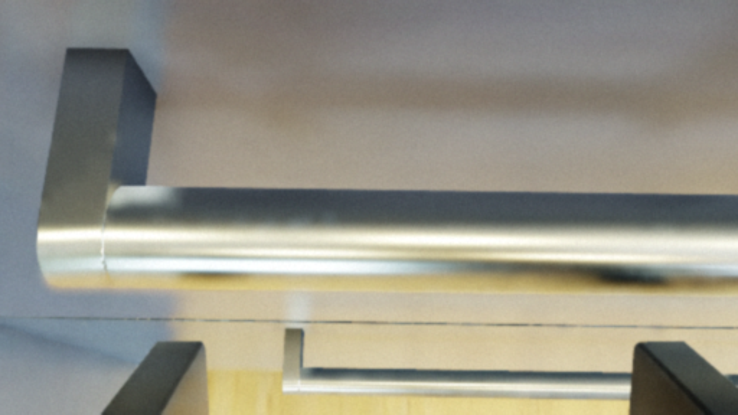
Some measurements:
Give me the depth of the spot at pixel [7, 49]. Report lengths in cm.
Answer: Approximately 10.9 centimetres.
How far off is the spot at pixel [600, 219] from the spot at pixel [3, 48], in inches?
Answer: Approximately 3.8 inches.
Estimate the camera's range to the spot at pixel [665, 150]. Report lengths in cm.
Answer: Approximately 14.4 centimetres.
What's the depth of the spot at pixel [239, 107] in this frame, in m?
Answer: Approximately 0.128 metres.
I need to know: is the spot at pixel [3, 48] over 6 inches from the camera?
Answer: No.
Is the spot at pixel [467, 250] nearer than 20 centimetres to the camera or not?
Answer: Yes.
